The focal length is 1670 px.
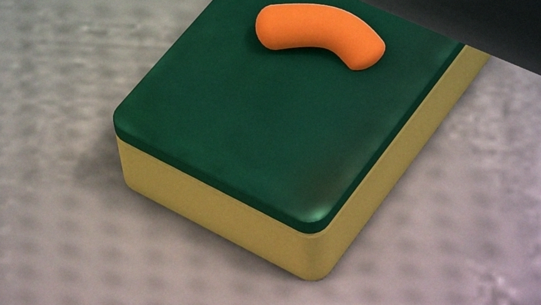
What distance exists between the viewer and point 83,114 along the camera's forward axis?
1.563 ft

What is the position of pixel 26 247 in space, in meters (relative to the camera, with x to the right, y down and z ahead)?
(-0.066, 0.026, 0.450)

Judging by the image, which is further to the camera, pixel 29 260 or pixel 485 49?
pixel 29 260

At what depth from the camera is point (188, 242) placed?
1.472 feet

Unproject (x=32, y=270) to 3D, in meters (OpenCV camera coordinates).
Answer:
(-0.063, 0.031, 0.445)

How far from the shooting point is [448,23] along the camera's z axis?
0.225 ft

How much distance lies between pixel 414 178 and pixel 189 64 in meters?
0.069

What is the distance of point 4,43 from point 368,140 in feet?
0.409

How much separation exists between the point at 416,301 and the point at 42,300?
0.098 m

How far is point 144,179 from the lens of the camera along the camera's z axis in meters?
0.451

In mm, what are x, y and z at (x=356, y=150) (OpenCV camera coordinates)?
(22, -1, 430)

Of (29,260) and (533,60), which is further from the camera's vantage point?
(29,260)

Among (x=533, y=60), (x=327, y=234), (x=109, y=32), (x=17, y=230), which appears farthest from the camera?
(x=109, y=32)

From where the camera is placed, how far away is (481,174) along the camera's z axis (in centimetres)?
45.8

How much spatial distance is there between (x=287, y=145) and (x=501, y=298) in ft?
0.224

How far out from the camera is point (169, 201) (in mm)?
451

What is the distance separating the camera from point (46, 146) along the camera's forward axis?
1.542 ft

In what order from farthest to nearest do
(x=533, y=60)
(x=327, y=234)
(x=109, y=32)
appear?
(x=109, y=32), (x=327, y=234), (x=533, y=60)

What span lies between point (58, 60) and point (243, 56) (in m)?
0.067

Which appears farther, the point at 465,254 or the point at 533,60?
the point at 465,254

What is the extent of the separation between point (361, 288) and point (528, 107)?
0.077 metres

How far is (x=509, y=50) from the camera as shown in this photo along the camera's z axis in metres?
0.068

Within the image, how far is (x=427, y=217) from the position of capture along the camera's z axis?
0.450 m
